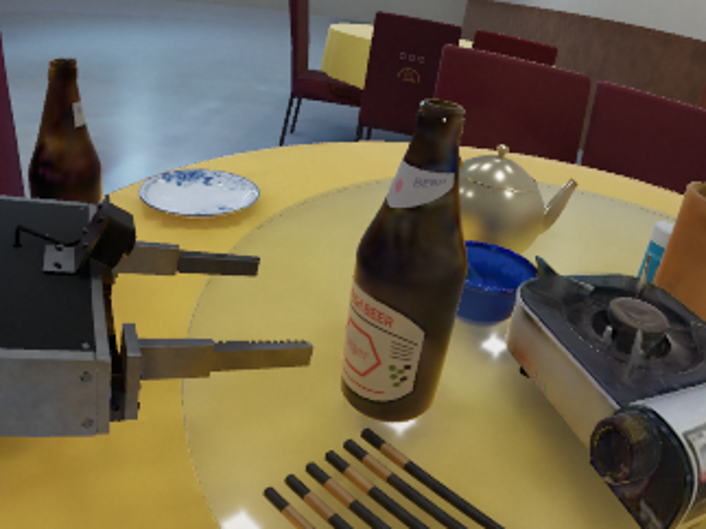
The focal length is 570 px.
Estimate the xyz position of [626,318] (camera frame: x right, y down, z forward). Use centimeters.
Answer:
(20.7, 4.2, 39.5)

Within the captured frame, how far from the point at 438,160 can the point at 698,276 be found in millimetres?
332

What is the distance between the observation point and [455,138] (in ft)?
1.050

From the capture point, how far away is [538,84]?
4.522 feet

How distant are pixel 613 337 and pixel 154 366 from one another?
13.25 inches

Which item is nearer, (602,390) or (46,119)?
(602,390)

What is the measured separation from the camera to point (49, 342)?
21.2cm

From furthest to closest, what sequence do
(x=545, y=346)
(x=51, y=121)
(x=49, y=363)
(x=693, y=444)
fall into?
1. (x=51, y=121)
2. (x=545, y=346)
3. (x=693, y=444)
4. (x=49, y=363)

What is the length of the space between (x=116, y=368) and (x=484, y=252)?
409 mm

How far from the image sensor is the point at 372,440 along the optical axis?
0.371 metres

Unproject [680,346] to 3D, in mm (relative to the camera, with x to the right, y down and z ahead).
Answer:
(267, 70, 407)

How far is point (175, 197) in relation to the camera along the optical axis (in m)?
0.749

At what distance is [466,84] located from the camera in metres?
1.387

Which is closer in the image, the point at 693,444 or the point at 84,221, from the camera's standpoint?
the point at 693,444

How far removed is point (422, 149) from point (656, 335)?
234 millimetres

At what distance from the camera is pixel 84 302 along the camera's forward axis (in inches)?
9.61

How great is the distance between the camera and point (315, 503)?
31.7 centimetres
